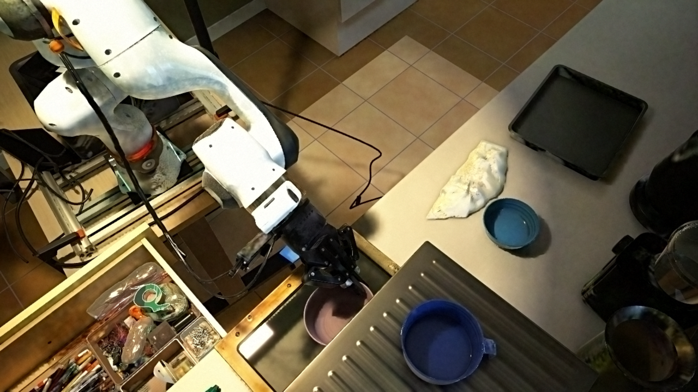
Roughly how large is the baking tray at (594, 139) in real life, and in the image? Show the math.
Real size ≈ 24.9 cm
Edges: (531, 95), (626, 144)
Apparent size = sqrt((626 - 531)^2 + (144 - 95)^2) = 107 px
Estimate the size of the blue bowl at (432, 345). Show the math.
Real size ≈ 10.8 cm
Edges: (412, 308), (469, 374)
Apparent size = sqrt((469 - 412)^2 + (374 - 308)^2) = 87 px
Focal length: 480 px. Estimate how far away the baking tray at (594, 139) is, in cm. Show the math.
Depth = focal length * real size / apparent size = 480 * 24.9 / 107 = 111.7 cm
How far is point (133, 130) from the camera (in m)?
1.073
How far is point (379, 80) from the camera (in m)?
2.573
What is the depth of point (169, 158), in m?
1.233
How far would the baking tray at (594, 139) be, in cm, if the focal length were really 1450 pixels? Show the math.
Depth = focal length * real size / apparent size = 1450 * 24.9 / 107 = 337.4 cm
